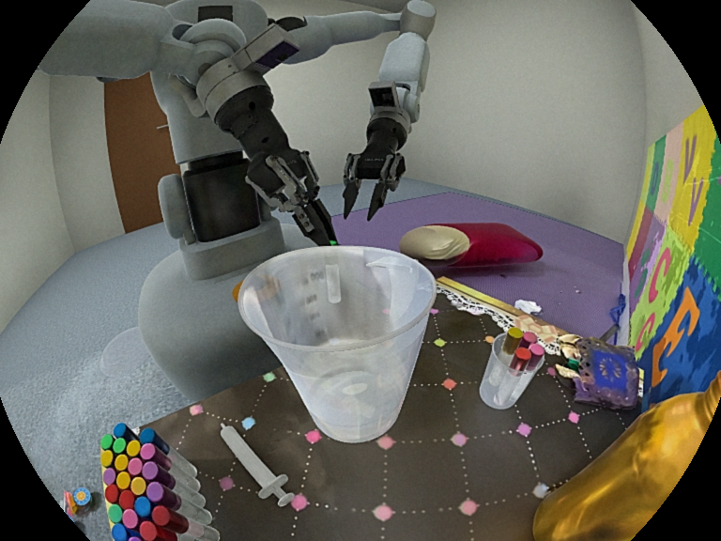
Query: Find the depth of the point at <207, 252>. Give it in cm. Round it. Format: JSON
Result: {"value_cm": 45}
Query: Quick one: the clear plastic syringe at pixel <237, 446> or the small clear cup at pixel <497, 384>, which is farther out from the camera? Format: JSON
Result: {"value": "small clear cup"}
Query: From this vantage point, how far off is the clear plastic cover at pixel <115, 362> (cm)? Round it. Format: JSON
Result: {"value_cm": 55}
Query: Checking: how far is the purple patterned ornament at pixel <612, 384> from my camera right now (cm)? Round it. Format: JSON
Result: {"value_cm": 19}
